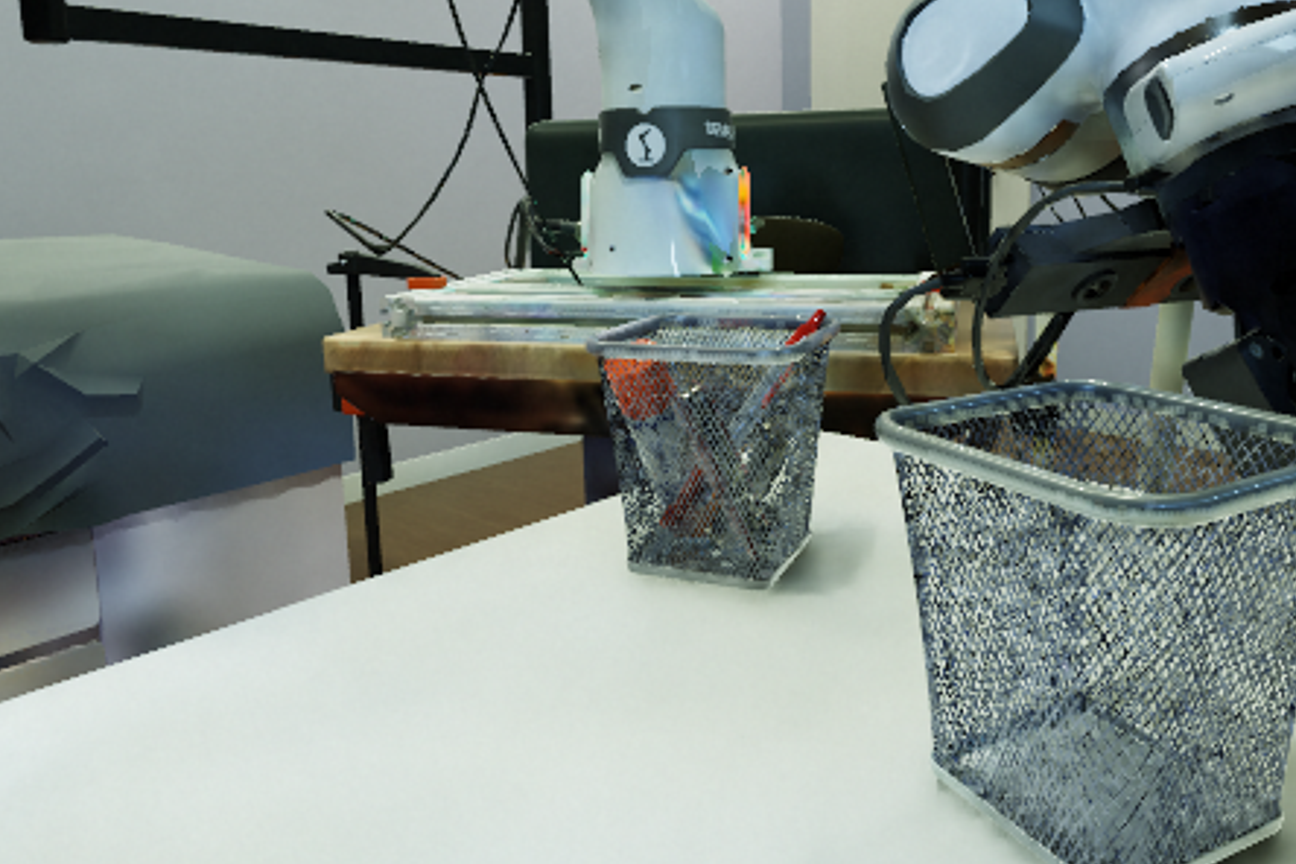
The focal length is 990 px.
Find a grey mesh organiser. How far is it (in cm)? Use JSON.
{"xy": [684, 567], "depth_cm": 45.4}
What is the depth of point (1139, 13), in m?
0.407
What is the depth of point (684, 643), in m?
0.384
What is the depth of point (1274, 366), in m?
0.350
